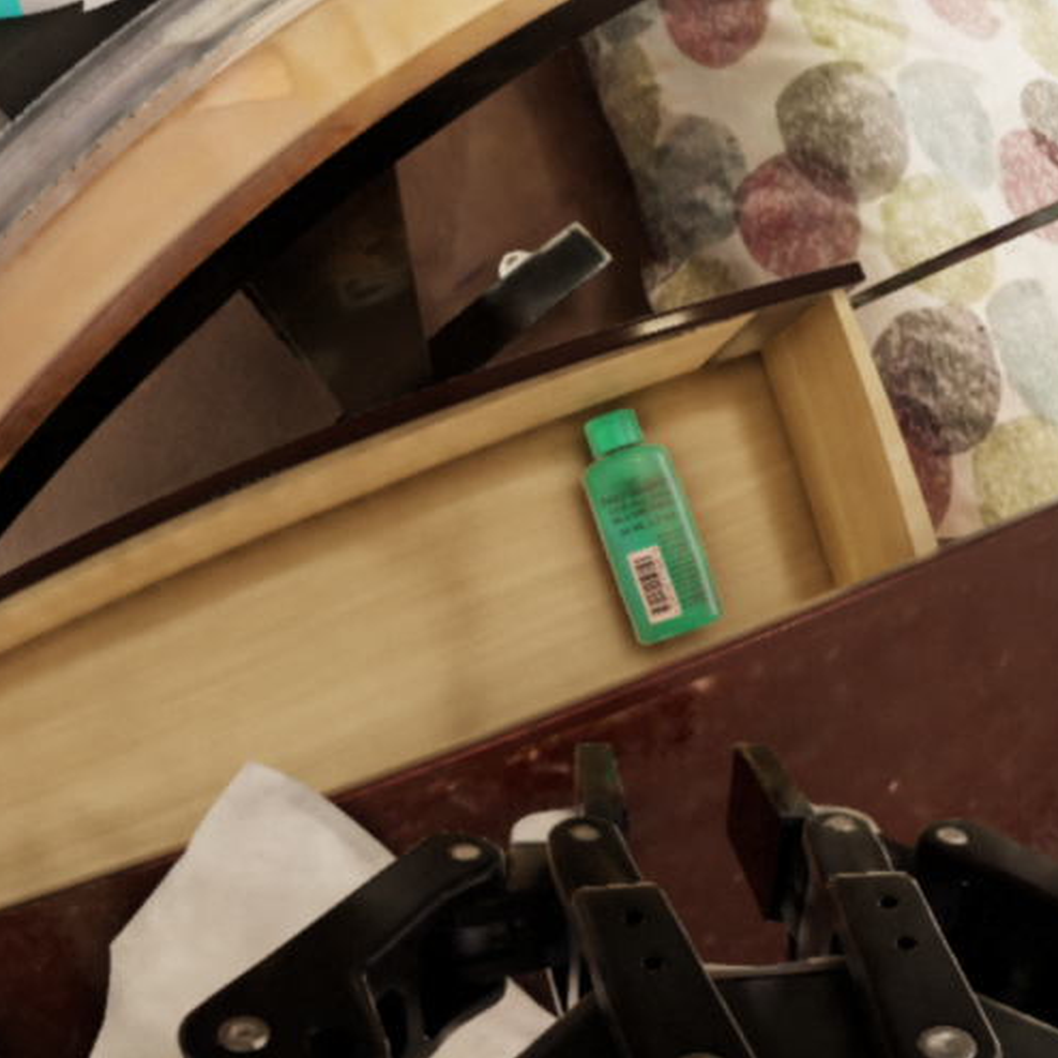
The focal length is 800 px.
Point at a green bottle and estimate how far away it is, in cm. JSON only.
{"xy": [652, 542], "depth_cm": 33.1}
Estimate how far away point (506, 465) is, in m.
0.348
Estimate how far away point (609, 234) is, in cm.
100.4
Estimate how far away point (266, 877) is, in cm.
20.8
